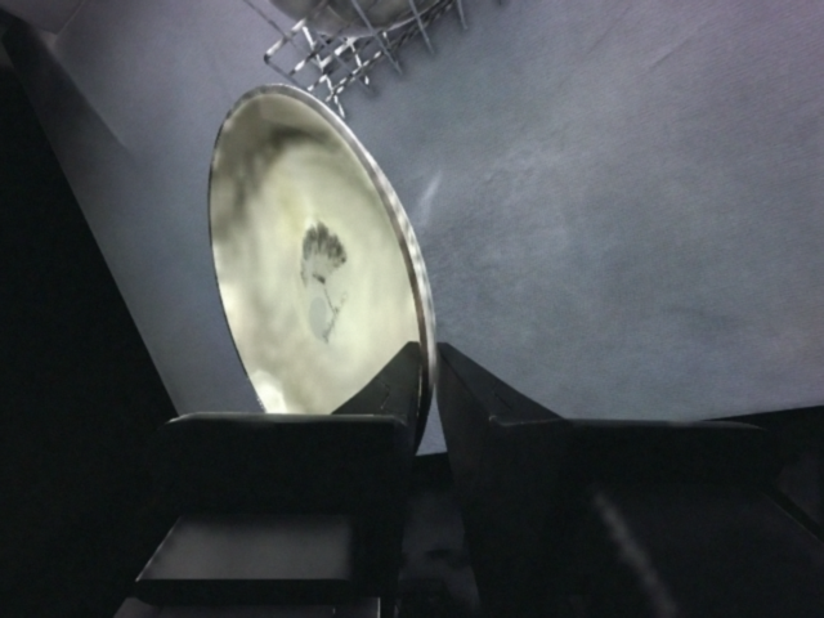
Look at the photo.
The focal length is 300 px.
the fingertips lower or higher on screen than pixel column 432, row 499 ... Higher.
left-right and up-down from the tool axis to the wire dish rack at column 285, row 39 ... 3in to the left; 5in up.
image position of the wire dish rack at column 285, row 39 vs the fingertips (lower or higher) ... Higher.
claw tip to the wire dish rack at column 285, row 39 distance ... 8in.
